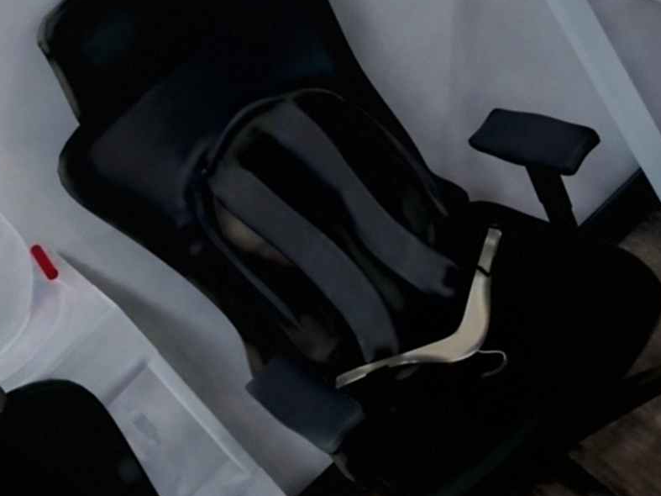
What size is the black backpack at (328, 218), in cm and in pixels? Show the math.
Physical size ≈ 42.7 cm
Endpoints: (241, 110), (408, 316)
Size in pixels = sqrt((408 - 241)^2 + (316 - 110)^2) = 265 px
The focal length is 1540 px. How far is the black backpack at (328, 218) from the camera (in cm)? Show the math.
Depth = focal length * physical size / size in pixels = 1540 * 42.7 / 265 = 248.1 cm
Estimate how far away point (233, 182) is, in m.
2.34
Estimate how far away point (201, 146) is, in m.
2.42
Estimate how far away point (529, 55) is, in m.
2.82
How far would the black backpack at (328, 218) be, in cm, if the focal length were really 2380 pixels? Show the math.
Depth = focal length * physical size / size in pixels = 2380 * 42.7 / 265 = 383.5 cm
